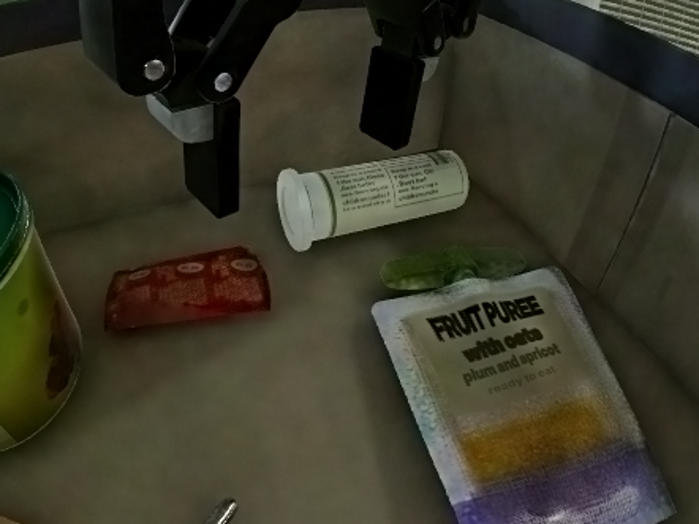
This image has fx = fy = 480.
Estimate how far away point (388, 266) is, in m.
0.184
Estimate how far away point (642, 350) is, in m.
0.162
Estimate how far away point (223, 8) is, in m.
0.122
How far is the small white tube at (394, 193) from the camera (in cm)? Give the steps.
Actual size: about 2.9 cm
Endpoints: (388, 159), (400, 221)
Size in pixels = sqrt((400 - 388)^2 + (221 - 159)^2) = 63 px
Distance = focal length * actual size / size in pixels = 480 * 2.9 / 63 = 22.1 cm
